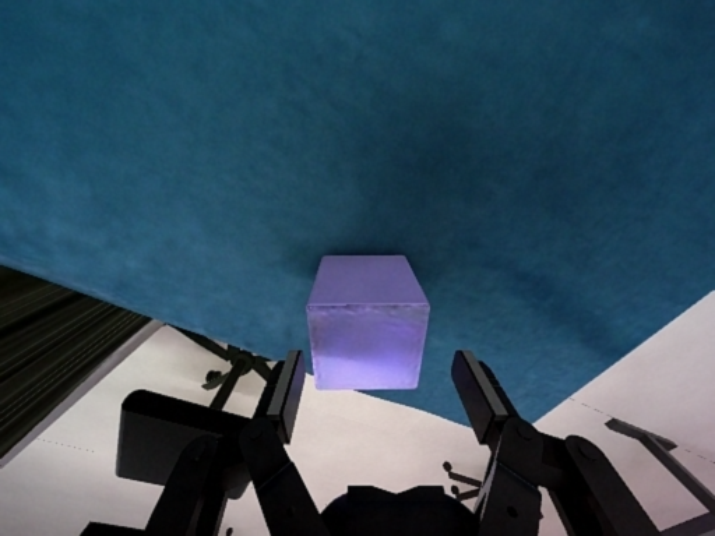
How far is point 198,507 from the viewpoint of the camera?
71 mm

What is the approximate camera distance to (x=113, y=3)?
0.128 metres

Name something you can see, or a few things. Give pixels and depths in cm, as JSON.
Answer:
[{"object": "purple cube", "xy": [374, 298], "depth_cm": 13.3}]

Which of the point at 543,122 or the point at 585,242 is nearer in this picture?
the point at 543,122

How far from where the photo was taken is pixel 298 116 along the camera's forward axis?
15.1 centimetres

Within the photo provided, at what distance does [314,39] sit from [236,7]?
0.044 meters

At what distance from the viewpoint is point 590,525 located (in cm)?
7.9

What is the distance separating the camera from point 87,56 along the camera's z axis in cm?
13.7

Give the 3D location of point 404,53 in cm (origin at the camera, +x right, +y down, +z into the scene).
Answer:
(2.8, -12.8, 13.8)

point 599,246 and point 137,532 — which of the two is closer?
point 599,246

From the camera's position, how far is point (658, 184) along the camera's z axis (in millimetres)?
172

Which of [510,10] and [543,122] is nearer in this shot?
[510,10]

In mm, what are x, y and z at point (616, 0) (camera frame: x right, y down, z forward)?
(145, -149, 129)

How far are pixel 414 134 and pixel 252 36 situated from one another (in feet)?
0.364

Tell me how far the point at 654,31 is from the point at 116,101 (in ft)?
1.074

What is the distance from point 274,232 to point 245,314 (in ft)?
0.294

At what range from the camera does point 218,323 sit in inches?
8.78

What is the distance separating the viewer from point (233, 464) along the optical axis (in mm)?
83
